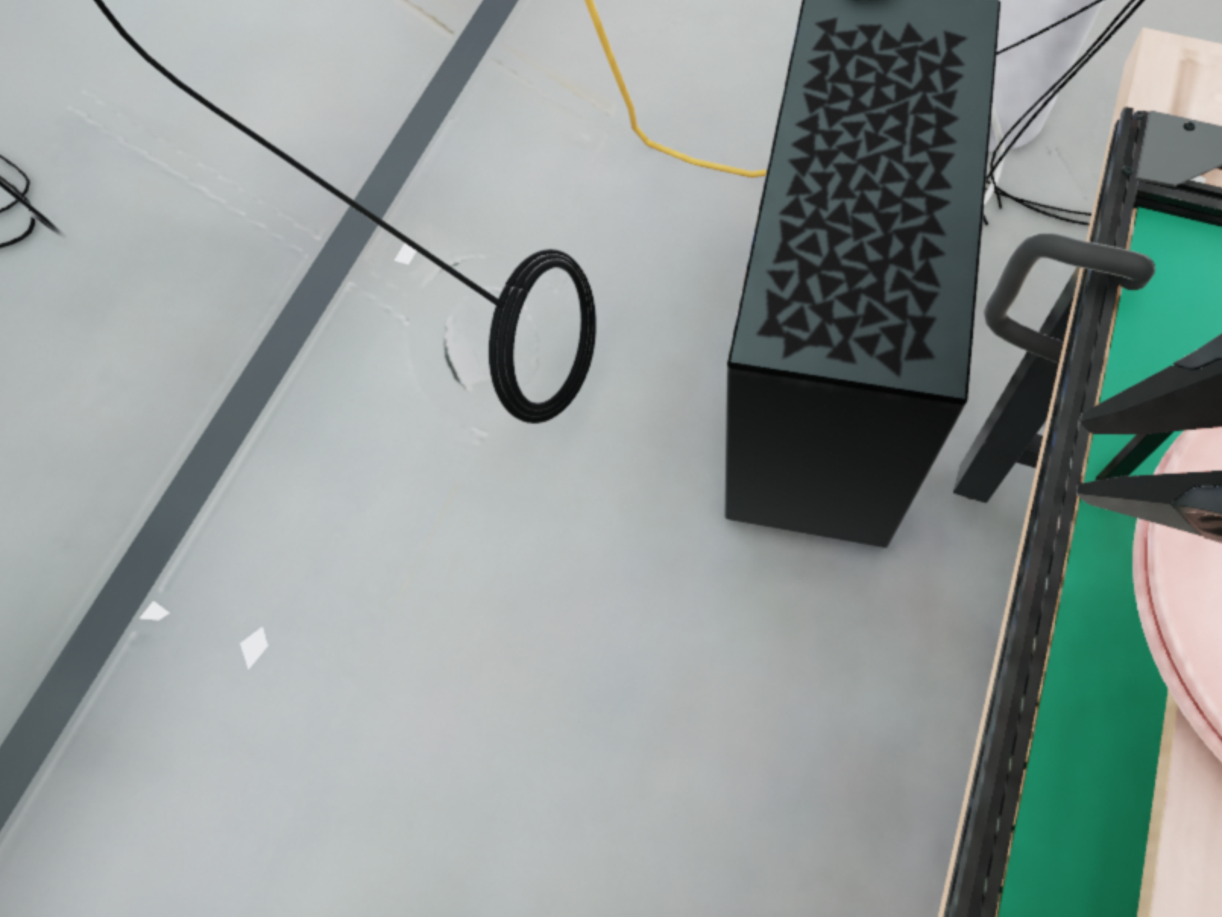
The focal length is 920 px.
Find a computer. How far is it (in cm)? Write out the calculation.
Position in the image: (873, 154)
Endpoints: (754, 232), (978, 273)
Apparent span = sqrt((978 - 754)**2 + (273 - 232)**2) = 228 px
Real span ~ 23.7 cm
Distance from the camera = focal length * real span / apparent span = 920 * 23.7 / 228 = 95.6 cm
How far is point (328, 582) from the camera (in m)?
1.35
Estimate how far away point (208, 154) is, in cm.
172.9
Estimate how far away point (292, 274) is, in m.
1.60
